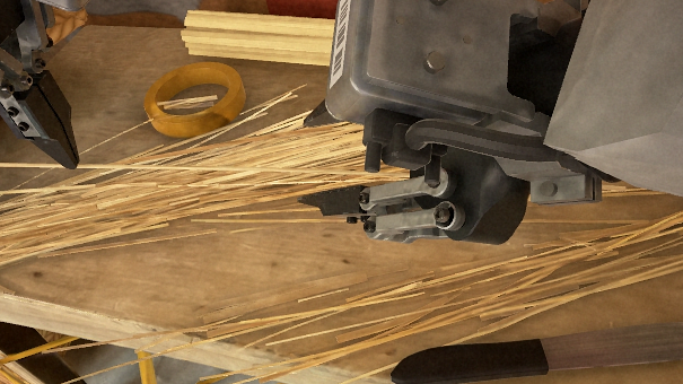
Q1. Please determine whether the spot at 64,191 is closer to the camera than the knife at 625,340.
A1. No

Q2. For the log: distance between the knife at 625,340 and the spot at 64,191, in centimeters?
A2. 46.8 cm

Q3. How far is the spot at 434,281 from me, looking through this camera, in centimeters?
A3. 40.5 cm

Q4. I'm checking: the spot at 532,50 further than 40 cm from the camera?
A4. No

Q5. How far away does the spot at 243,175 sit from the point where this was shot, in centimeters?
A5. 48.9 cm

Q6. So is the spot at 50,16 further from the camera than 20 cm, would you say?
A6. Yes

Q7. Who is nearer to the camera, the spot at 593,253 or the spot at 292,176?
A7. The spot at 593,253

